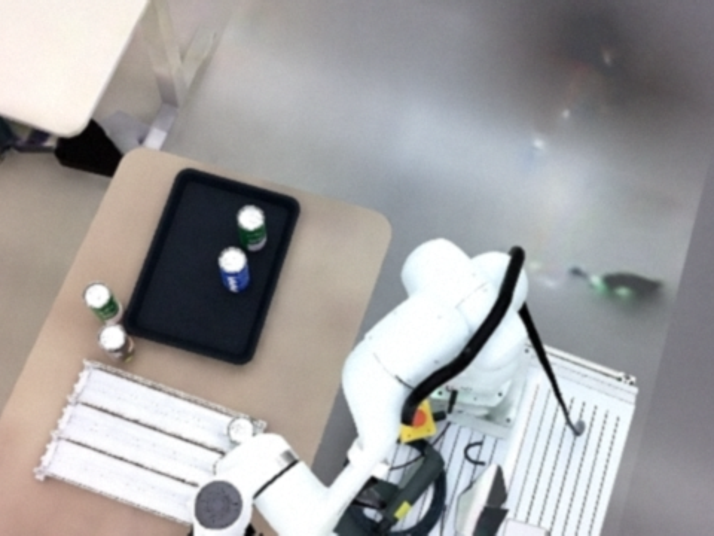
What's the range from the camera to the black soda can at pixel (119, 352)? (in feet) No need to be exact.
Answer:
About 6 ft.
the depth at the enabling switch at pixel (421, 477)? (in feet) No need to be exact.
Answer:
Roughly 6 ft from the viewpoint.
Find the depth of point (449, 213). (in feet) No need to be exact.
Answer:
10 ft or so.
